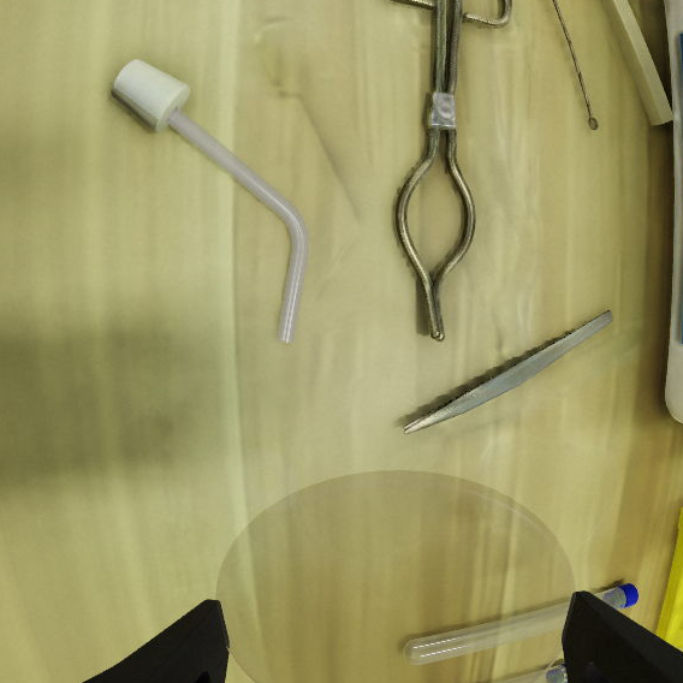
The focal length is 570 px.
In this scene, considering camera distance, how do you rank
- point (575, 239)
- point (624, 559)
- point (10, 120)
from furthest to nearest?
point (624, 559) → point (575, 239) → point (10, 120)

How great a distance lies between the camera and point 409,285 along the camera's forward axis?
0.819 feet

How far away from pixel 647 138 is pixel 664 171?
0.072 ft

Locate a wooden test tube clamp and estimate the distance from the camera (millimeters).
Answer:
(642, 66), 256 millimeters

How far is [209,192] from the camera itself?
222 millimetres

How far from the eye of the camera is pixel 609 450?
0.296m

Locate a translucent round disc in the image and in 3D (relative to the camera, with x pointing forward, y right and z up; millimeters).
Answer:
(493, 586), at (96, 28, -45)

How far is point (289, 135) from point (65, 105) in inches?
3.74

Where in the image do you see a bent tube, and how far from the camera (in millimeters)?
(300, 233), 227 millimeters

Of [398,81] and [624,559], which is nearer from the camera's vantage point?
[398,81]

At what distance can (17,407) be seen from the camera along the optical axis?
0.696 feet

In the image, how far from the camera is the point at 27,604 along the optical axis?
0.729 feet

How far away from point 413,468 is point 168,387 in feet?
0.392

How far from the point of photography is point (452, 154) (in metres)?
0.239

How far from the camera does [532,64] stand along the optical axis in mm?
249

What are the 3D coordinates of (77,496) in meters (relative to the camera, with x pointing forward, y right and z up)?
(0.224, -0.117, -0.065)

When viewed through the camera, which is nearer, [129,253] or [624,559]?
[129,253]

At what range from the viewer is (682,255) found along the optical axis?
0.274 m

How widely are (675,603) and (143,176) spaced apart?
1.382 feet

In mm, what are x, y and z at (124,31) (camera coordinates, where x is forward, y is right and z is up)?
(201, -91, 130)
